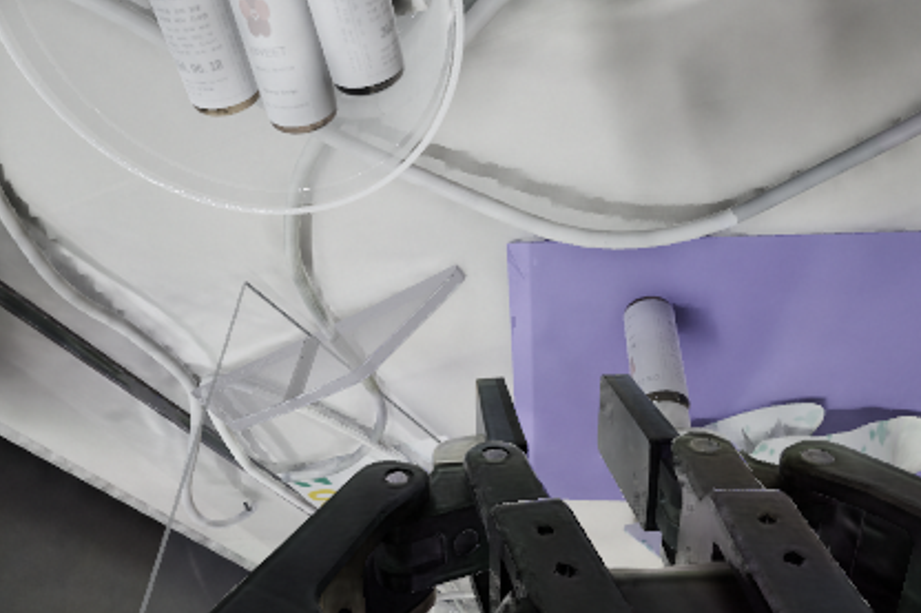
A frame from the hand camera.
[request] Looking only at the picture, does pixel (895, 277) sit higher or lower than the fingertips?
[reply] Higher.
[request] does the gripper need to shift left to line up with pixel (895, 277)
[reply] No.
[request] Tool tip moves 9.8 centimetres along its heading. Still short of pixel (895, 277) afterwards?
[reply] Yes.
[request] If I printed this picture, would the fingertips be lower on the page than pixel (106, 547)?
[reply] No.
